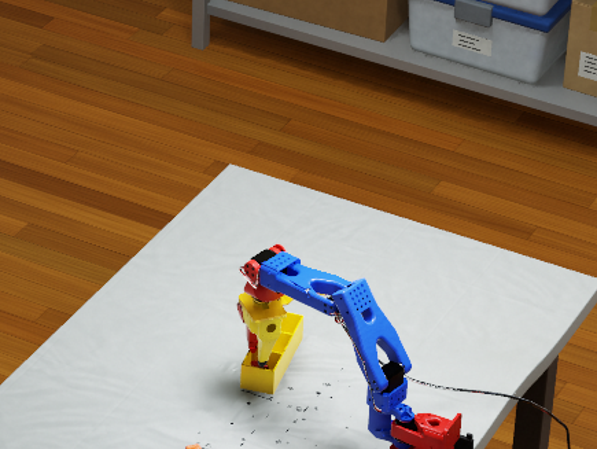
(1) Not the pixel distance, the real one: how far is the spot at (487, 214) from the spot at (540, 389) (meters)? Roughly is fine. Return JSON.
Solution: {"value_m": 1.5}
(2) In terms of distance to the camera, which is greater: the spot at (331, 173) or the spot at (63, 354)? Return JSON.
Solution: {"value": "spot at (331, 173)"}
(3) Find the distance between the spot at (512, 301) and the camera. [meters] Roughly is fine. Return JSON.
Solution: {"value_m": 4.1}
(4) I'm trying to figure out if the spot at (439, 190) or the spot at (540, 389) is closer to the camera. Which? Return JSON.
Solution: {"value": "spot at (540, 389)"}
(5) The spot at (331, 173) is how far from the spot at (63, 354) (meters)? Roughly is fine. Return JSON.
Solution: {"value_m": 1.9}
